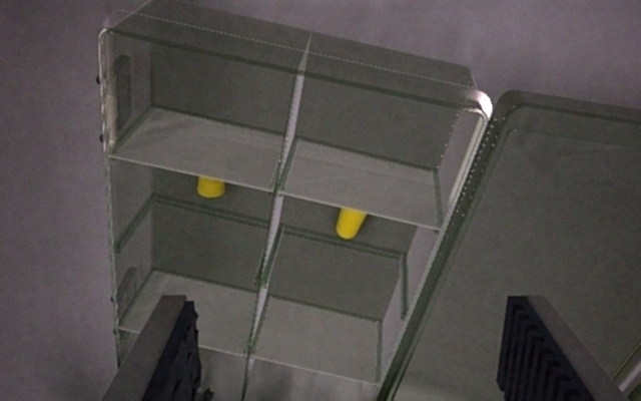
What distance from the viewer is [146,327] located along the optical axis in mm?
116

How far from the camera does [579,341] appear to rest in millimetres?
111

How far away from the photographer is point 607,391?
97 millimetres

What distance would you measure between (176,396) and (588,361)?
81 millimetres

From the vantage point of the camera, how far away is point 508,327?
0.418 feet

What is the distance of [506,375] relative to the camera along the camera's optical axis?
131 millimetres

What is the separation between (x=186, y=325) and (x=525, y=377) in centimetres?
7.3

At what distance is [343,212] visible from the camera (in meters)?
0.244

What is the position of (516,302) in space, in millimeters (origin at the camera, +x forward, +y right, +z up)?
(125, 44, -23)

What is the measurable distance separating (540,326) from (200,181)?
16.6 cm

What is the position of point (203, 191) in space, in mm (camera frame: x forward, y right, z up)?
(245, -52, 4)

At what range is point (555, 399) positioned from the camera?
0.104 meters

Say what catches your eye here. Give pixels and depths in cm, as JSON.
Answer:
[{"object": "divider", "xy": [296, 341], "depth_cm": 27.1}]

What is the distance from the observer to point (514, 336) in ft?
0.405

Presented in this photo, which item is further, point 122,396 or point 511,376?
point 511,376
